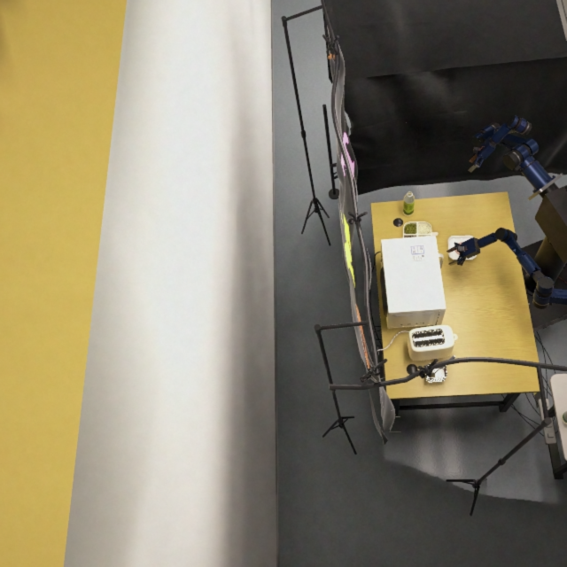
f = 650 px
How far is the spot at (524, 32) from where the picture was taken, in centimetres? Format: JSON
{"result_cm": 324}
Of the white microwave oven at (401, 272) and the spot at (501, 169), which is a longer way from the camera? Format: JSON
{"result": "spot at (501, 169)"}
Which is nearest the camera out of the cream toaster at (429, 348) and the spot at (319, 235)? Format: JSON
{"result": "cream toaster at (429, 348)"}
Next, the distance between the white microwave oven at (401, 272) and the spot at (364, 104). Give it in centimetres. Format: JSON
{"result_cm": 103}
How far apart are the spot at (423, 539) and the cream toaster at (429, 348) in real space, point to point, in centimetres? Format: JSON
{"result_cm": 123}
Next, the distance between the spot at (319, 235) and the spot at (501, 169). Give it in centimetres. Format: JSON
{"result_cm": 137}
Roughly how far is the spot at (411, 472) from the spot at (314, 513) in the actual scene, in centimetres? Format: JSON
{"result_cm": 63}
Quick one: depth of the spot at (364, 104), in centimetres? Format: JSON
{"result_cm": 373}
